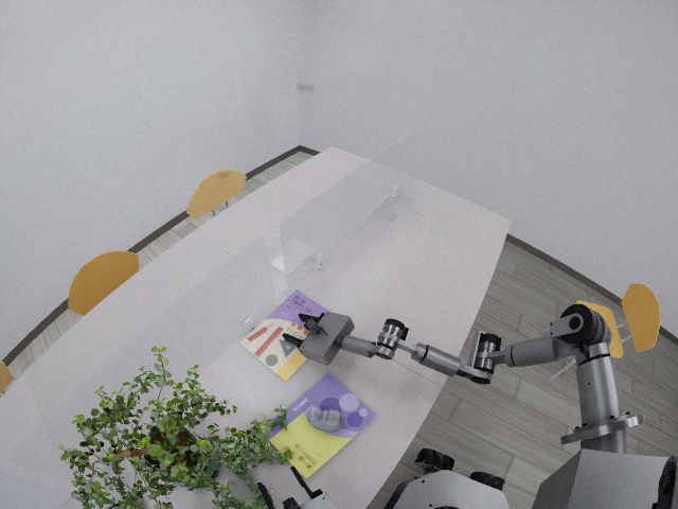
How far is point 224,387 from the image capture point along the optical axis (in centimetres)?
75.7

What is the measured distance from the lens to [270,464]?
619 mm

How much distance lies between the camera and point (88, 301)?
1.118 meters

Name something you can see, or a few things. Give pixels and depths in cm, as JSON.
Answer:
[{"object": "chair", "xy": [644, 305], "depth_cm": 110.4}, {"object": "green potted plant", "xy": [165, 455], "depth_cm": 41.4}]

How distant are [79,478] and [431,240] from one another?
1384mm

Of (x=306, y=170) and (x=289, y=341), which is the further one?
(x=306, y=170)

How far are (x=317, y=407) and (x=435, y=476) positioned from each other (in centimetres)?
69.2

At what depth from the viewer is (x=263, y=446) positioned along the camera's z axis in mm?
540

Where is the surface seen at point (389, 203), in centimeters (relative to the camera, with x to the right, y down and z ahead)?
(23.6, -24.1, 139.2)

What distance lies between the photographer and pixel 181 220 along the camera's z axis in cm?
235.7

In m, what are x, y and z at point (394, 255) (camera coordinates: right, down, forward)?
(0.215, 0.002, 1.155)

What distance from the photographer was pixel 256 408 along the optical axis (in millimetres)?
724

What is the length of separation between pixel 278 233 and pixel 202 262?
324 mm

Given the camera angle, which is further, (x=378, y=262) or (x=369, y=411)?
(x=378, y=262)

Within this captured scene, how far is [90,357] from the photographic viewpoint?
2.446 feet

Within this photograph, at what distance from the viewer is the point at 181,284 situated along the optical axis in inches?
39.32

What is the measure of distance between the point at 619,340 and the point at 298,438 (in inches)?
74.40

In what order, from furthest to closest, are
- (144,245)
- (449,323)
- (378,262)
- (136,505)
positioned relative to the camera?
(144,245) → (378,262) → (449,323) → (136,505)
